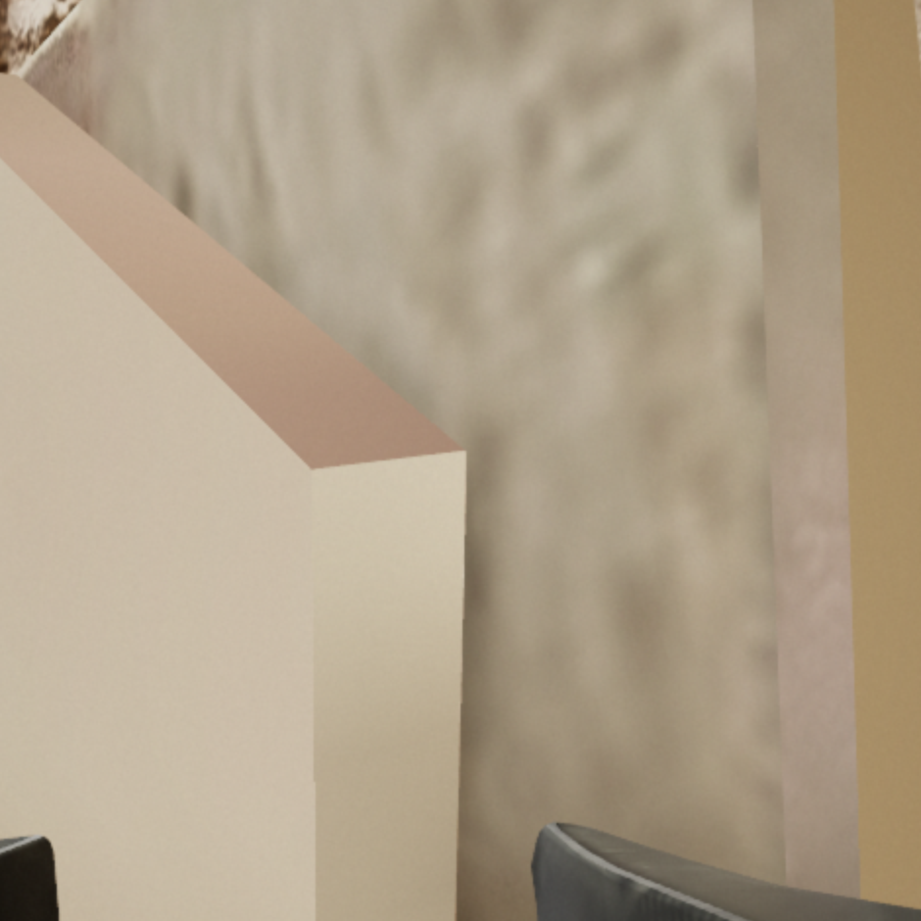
What's the approach distance from the fingertips to the spot at (79, 16)? 0.09 m
Homework: given the wrist camera view, must the robot's hand move up or down to point directly at the spot at (79, 16)? Up
Determine the vertical component, in the gripper camera image, of the spot at (900, 373)'s offset from the gripper's pointing line. 0.04 m up
